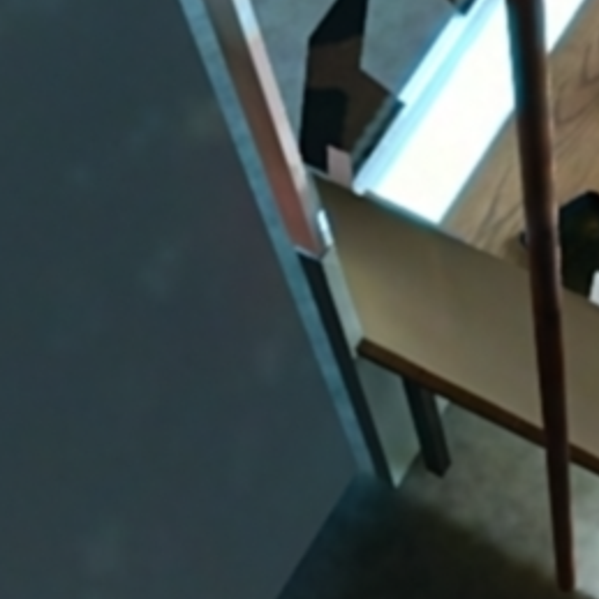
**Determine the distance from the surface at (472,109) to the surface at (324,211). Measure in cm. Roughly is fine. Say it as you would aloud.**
fifty-six centimetres

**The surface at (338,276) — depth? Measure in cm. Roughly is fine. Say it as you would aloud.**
two hundred sixty centimetres

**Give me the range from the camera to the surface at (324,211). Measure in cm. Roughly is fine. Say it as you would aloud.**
two hundred forty-one centimetres

